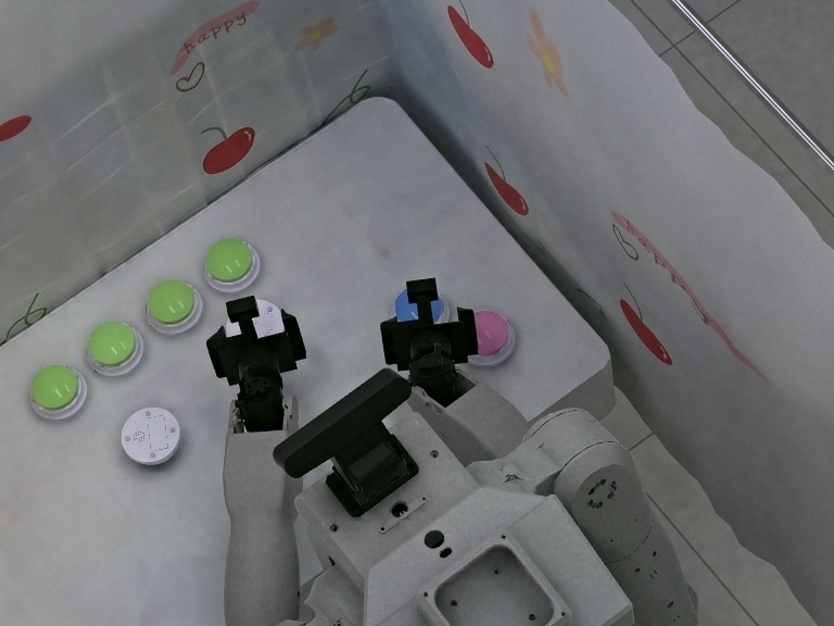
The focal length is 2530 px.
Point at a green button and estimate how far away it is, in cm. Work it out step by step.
Position in the image: (114, 349)
Edges: (86, 349), (144, 349)
Apparent span = 144 - 86 = 58 px
Real span ≈ 8.6 cm
Depth = focal length * real span / apparent span = 2530 * 8.6 / 58 = 375.1 cm
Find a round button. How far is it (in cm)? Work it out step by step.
Position in the image: (160, 441)
Edges: (121, 436), (179, 436)
Apparent span = 179 - 121 = 58 px
Real span ≈ 8.7 cm
Depth = focal length * real span / apparent span = 2530 * 8.7 / 58 = 379.5 cm
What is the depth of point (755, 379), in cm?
327.3
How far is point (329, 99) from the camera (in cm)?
393.3
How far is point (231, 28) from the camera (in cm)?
360.3
